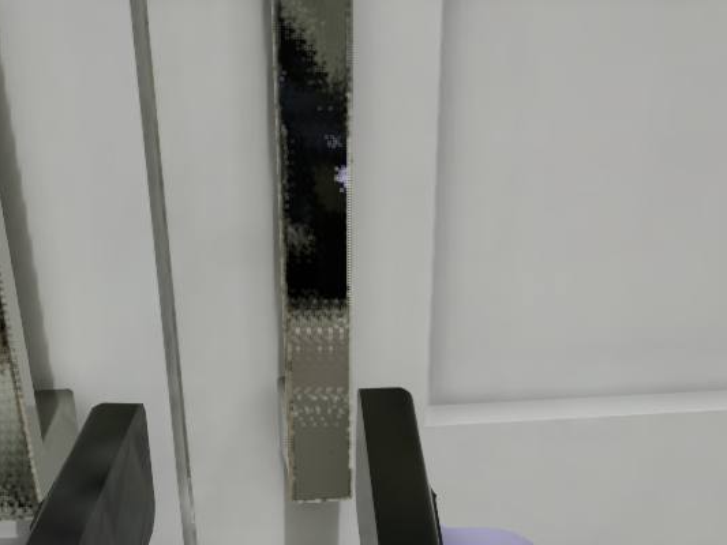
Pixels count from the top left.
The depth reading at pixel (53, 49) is 16.5 centimetres.
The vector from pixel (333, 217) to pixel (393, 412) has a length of 4.5 centimetres.
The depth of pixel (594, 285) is 20.8 centimetres.
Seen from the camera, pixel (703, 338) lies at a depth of 21.7 centimetres.
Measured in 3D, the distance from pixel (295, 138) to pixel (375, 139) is 3.7 centimetres.
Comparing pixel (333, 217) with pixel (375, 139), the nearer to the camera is pixel (333, 217).
